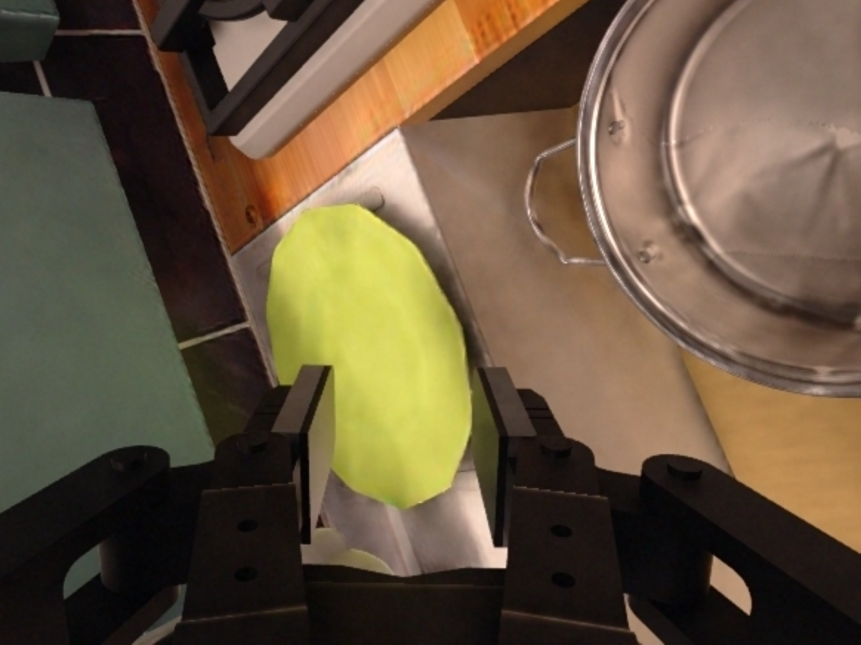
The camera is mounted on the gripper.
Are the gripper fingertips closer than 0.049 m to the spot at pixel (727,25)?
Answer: Nope.
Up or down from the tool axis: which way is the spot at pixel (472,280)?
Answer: Up.
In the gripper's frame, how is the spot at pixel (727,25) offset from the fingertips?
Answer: Right 0.077 m; up 0.085 m; forward 0.036 m.
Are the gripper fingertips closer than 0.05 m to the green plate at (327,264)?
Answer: Nope.
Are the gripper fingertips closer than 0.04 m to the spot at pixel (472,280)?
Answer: Nope.
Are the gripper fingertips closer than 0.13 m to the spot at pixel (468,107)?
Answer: Yep.
